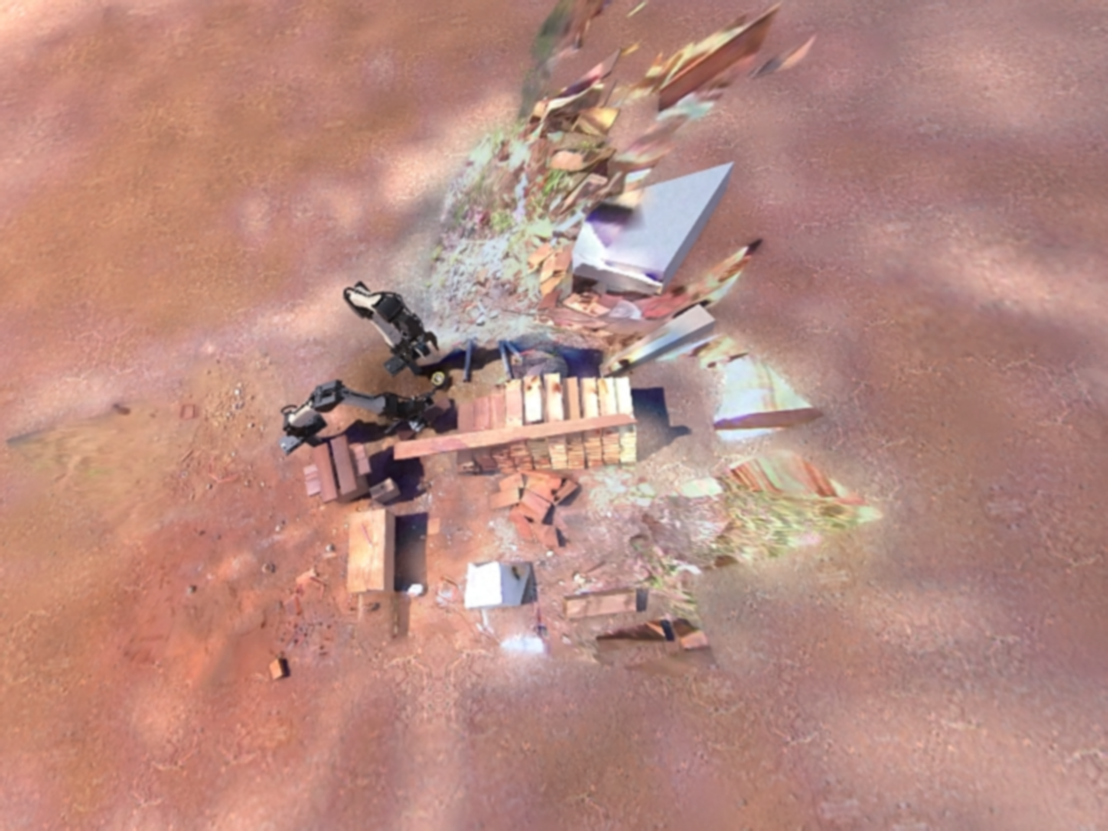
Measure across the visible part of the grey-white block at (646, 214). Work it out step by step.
True size ~ 43.9 cm
Edge pixels: (616, 196), (693, 242)
Size in pixels = sqrt((693 - 616)**2 + (242 - 196)**2) = 90 px
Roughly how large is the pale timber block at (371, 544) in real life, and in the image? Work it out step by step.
True size ~ 32.0 cm
Edge pixels: (370, 594), (372, 510)
Size in pixels = sqrt((372 - 370)**2 + (594 - 510)**2) = 84 px
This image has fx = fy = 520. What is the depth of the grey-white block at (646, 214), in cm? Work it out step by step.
Depth = focal length * true size / size in pixels = 520 * 43.9 / 90 = 253.6 cm
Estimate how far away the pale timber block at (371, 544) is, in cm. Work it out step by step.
Depth = focal length * true size / size in pixels = 520 * 32.0 / 84 = 198.1 cm
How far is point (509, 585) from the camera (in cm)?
200.6
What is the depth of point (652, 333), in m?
2.369
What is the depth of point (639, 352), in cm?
233.7
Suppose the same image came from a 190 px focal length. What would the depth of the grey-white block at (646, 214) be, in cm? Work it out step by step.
Depth = focal length * true size / size in pixels = 190 * 43.9 / 90 = 92.7 cm
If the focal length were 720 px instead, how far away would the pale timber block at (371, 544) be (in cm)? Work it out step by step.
Depth = focal length * true size / size in pixels = 720 * 32.0 / 84 = 274.3 cm
